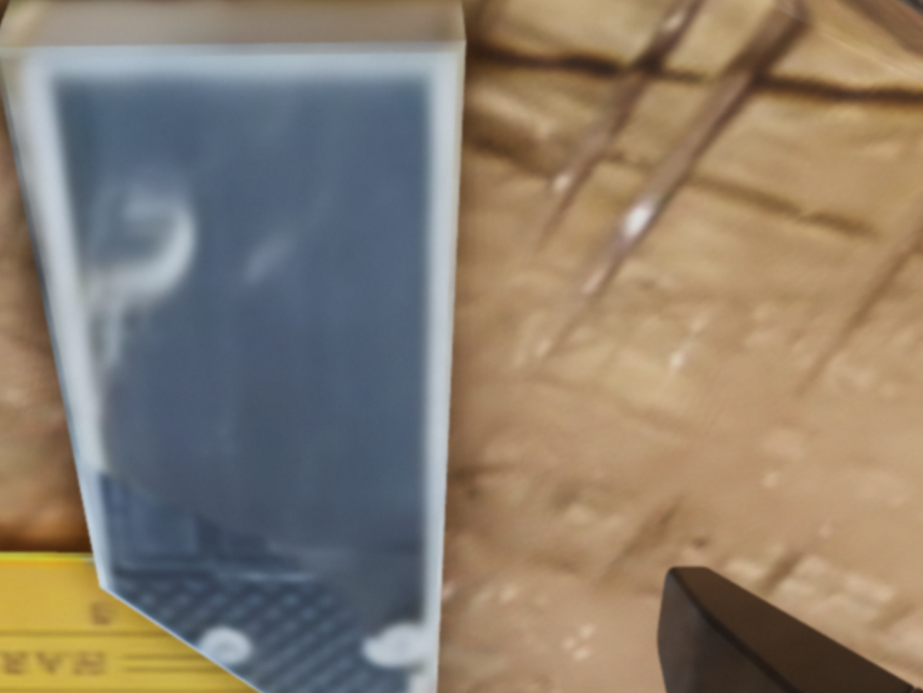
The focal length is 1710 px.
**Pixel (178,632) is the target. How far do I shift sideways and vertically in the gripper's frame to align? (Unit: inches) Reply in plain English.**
The alignment correction needed for pixel (178,632) in the tool frame is 0.4 in to the left and 1.1 in down.

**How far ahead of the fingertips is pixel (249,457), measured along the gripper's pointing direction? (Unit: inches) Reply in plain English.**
The approach-axis offset between the TCP and pixel (249,457) is 0.9 in.

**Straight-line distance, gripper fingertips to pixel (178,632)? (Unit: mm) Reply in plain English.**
The gap from the gripper tips to pixel (178,632) is around 40 mm.

